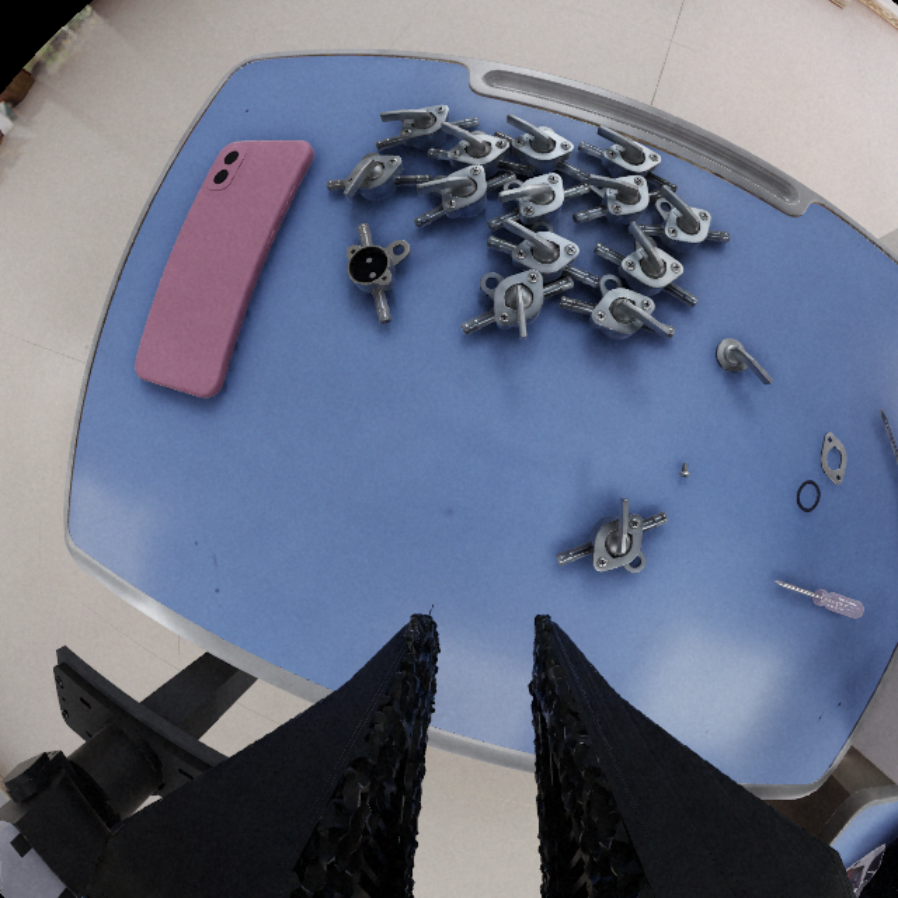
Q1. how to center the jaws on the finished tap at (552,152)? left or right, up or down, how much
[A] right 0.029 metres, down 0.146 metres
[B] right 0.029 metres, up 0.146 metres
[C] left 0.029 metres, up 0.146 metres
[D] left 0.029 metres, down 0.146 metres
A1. [B]

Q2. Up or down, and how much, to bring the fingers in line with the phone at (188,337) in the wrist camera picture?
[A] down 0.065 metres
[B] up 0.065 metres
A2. [B]

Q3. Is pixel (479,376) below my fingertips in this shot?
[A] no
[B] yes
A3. [A]

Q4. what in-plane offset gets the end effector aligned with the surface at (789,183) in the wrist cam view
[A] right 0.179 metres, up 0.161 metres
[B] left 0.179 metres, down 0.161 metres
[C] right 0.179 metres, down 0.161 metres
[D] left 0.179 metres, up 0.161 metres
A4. [A]

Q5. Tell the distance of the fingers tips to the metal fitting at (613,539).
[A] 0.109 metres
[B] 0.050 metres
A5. [A]

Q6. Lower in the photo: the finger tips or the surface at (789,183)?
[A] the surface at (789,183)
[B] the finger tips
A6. [B]

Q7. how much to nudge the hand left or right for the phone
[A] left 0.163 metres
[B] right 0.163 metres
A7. [A]

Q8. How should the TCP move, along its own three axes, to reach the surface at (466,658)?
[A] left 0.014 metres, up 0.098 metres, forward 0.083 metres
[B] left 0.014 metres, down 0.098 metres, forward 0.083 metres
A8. [B]

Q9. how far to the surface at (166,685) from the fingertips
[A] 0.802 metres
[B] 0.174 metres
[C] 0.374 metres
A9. [C]

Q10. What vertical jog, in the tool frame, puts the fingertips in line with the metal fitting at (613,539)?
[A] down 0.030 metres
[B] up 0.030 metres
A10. [A]

